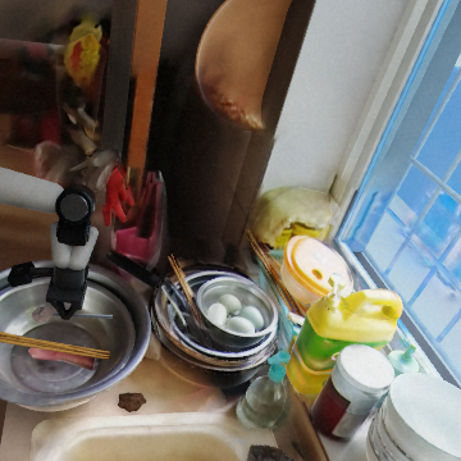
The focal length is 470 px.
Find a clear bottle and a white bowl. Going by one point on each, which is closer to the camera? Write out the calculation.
Clear bottle: at (265, 405), depth ≈ 86.3 cm
White bowl: at (427, 420), depth ≈ 78.3 cm
Depths: 78.3 < 86.3
Closer to the camera: white bowl
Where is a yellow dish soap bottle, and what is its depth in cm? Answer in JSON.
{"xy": [380, 322], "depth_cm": 80.3}
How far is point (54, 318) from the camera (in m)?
1.017
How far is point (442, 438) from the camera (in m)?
0.764
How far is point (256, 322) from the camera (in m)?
0.975
